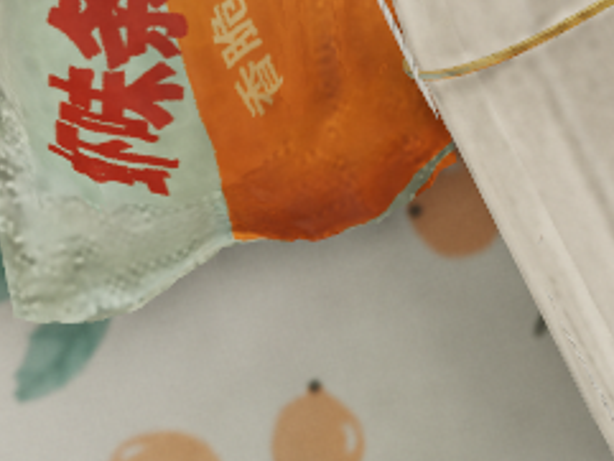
Estimate depth: the spot at pixel (169, 375).
About 345mm.

Estimate depth: the spot at pixel (47, 271).
About 327mm.

Estimate depth: the spot at pixel (508, 301).
About 352mm.

Estimate depth: the spot at pixel (243, 47).
About 305mm.

Estimate depth: the spot at pixel (108, 21).
About 298mm.

Estimate depth: the spot at pixel (179, 177).
About 315mm.

need distance the spot at pixel (108, 21) to the spot at pixel (169, 375)
Around 79mm.

distance camera the spot at pixel (447, 212)
Depth: 346mm.

